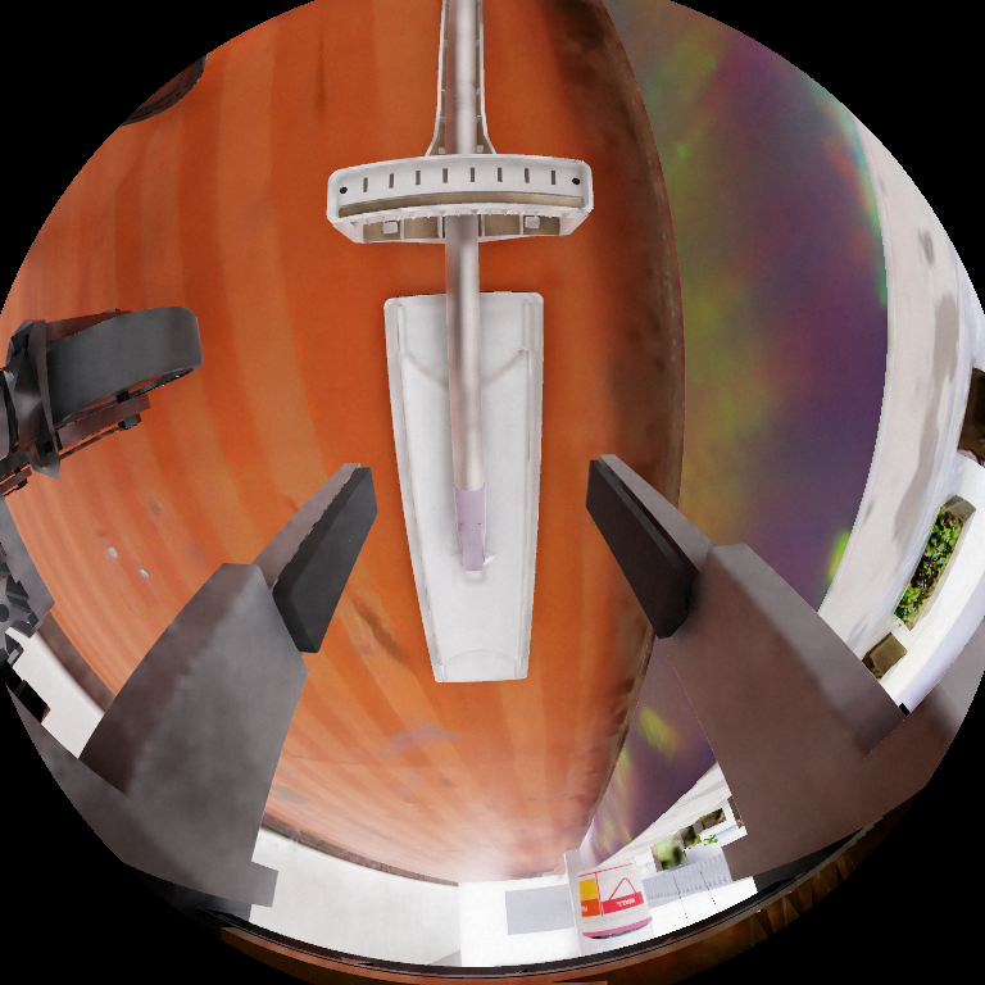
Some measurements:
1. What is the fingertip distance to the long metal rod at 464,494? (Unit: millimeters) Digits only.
179
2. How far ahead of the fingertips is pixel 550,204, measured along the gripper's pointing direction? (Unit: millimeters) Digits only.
125
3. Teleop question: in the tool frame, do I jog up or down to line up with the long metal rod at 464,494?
down
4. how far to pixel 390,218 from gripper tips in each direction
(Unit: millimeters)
47 left, 105 up and 127 forward
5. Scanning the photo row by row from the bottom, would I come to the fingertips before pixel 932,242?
yes
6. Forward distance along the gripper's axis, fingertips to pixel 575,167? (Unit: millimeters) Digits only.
126
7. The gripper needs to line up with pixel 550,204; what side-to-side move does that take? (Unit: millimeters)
41 right
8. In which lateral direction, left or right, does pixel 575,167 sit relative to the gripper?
right
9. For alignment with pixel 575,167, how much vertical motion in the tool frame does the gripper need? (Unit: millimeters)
140 up
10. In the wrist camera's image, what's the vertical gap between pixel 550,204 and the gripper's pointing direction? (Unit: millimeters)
112 up
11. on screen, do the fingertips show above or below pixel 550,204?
below
